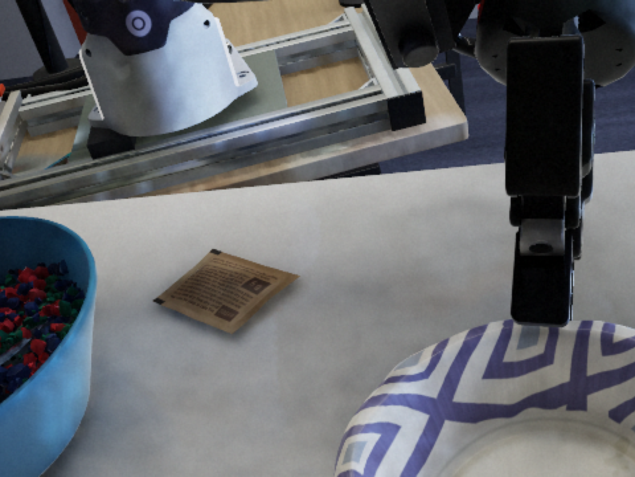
Estimate how far from the lens the point at [541, 40] is.
About 27.1 cm from the camera.
Identify whichever of the point at [220, 76] and the brown packet seen at [224, 285] lies farther from the camera.
The point at [220, 76], it's more distant.
From this vantage point, how far off is the gravel seen at [56, 288]?
Looks like 39.0 cm.
is the camera less than 40 cm away from the point at [338, 460]
(Y/N)
Y.
Checking: how far is the point at [19, 390] from my camera right now?
29.5 cm.
Straight-line distance, the brown packet seen at [224, 285] to the point at [338, 460]?
Roughly 16.4 cm.
What is the depth value of the point at [300, 213]?
Roughly 47.5 cm.
How far away from the viewer does the point at [277, 468] sit?
Looks like 32.2 cm.
